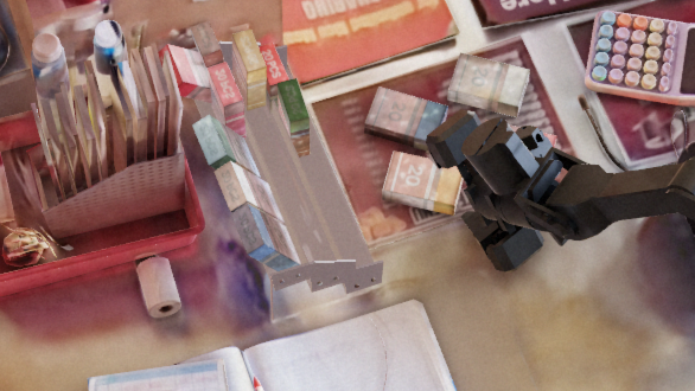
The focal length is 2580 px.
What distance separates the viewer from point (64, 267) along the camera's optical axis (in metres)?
2.874

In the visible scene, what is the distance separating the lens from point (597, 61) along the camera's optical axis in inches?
119.36

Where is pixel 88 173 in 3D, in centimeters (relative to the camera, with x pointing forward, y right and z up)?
(287.7, -29.0, 2.5)

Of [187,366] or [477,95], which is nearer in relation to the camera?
[187,366]

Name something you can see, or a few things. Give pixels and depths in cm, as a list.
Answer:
- yellow box (243, 58): 291.2 cm
- pink calculator (633, 59): 303.4 cm
- green box (299, 128): 291.5 cm

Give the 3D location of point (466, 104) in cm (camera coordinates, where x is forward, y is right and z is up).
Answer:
(302.6, 14.0, 10.7)

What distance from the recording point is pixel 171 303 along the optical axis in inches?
112.76

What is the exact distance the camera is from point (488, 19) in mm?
3084

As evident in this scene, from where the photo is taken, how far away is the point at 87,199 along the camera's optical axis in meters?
2.874

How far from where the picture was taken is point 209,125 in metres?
2.816

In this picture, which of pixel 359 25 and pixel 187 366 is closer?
pixel 187 366

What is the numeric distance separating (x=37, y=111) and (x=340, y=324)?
1.348 feet

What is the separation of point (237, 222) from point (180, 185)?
151 mm

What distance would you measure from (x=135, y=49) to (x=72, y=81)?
14.4cm

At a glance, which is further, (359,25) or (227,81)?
(359,25)

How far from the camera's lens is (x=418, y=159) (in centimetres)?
296.2

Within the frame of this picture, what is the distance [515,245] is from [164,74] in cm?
43.3

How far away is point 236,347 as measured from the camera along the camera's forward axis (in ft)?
9.310
